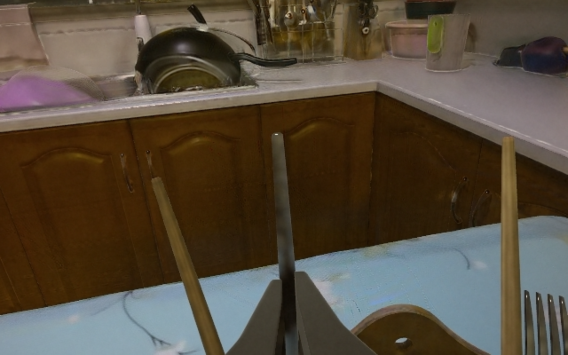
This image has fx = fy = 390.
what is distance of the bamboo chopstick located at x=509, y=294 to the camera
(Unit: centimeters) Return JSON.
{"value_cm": 14.5}
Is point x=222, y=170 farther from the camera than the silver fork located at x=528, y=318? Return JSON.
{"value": true}
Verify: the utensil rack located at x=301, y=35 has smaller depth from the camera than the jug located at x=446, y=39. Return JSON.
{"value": false}
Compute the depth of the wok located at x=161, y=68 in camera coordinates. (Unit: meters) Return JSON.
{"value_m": 1.111}
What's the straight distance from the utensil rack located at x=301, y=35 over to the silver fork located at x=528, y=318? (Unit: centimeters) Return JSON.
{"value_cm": 140.8}
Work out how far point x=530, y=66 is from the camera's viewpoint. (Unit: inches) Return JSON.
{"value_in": 45.0}
